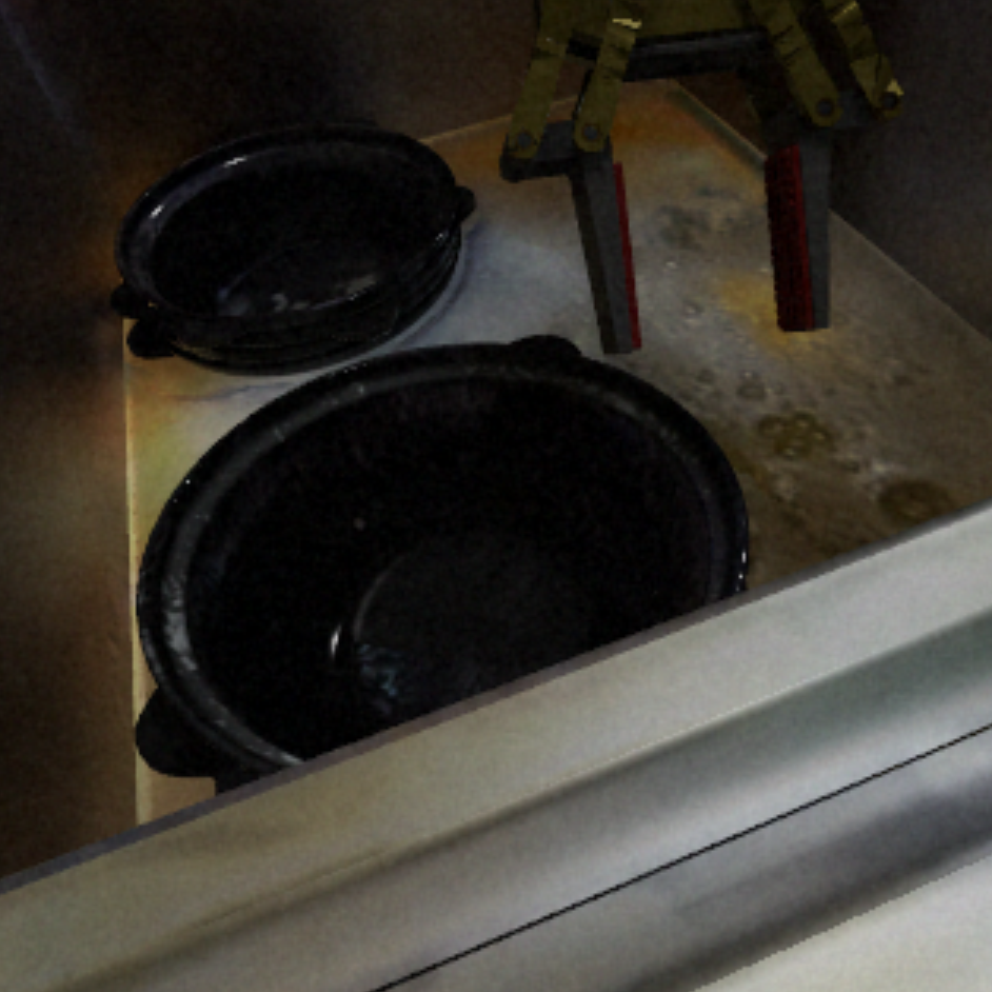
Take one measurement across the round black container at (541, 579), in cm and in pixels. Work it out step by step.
Real size ≈ 10.1 cm
Opposite edges: (366, 569), (606, 603)
Apparent size = √((606 − 366)² + (603 − 569)²) = 242 px
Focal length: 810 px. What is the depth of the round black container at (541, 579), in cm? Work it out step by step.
Depth = focal length × real size ÷ apparent size = 810 × 10.1 ÷ 242 = 33.8 cm
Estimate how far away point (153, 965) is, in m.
0.089
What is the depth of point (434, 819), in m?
0.095
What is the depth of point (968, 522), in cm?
11.3
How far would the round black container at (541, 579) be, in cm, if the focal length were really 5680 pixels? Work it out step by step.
Depth = focal length × real size ÷ apparent size = 5680 × 10.1 ÷ 242 = 237.1 cm
